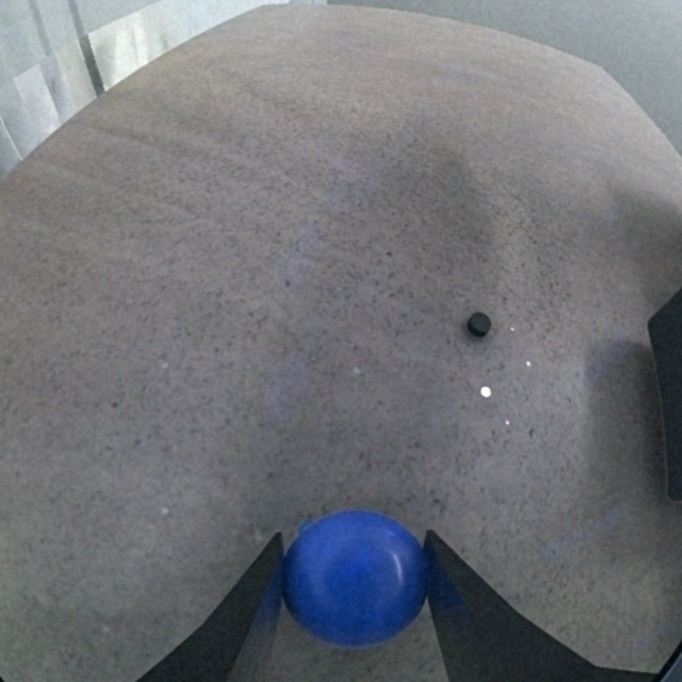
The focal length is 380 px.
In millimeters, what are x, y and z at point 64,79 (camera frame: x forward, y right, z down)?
(374, -416, -399)

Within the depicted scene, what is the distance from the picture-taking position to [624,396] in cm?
20.6

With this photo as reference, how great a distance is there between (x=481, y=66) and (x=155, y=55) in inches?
23.75

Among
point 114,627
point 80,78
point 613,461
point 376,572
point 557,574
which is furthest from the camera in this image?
point 80,78

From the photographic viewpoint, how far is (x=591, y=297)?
246 millimetres

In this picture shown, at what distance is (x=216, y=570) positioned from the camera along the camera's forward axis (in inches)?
6.03

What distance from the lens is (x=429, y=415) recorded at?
0.198 meters

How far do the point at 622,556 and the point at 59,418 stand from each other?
344mm

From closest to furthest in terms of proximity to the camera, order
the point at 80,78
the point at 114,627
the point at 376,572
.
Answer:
the point at 376,572 → the point at 114,627 → the point at 80,78

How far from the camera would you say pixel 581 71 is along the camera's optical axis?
59.1 cm

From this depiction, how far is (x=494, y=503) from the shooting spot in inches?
6.87

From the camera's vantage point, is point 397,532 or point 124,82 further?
point 124,82

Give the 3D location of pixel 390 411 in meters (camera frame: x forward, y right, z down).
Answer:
(0.199, 0.026, 0.037)

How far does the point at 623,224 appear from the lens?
0.979ft

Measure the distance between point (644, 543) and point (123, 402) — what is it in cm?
32.3

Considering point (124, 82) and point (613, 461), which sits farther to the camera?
point (124, 82)

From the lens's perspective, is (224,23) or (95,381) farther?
(224,23)

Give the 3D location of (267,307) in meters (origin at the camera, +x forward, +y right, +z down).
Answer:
(0.229, -0.045, -0.020)

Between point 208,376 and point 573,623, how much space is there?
0.811 ft

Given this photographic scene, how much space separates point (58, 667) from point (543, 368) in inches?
13.25

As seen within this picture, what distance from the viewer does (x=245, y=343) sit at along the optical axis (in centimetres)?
21.6

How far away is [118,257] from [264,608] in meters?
0.263

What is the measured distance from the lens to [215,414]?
0.635 ft
